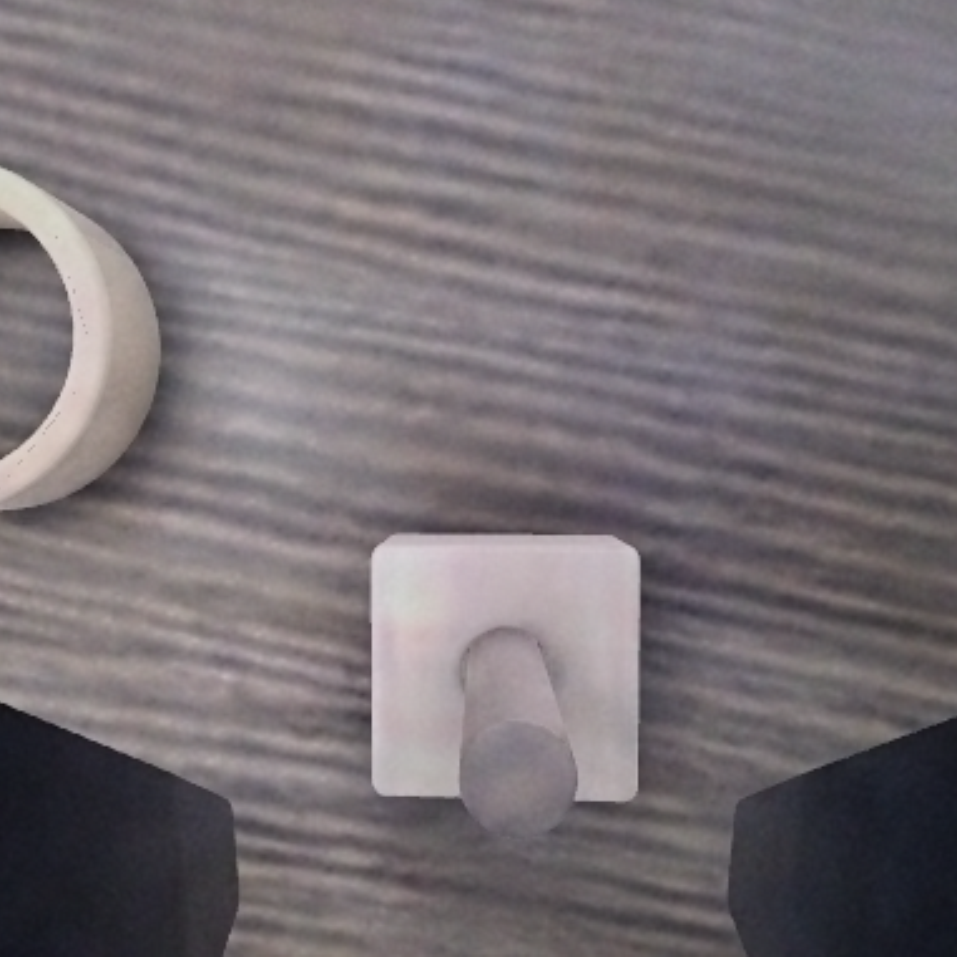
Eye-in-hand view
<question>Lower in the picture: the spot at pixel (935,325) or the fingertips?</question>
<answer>the fingertips</answer>
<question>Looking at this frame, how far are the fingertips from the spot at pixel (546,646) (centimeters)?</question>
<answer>2.3 cm</answer>
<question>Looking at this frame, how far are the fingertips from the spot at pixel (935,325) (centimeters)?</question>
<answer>8.4 cm</answer>
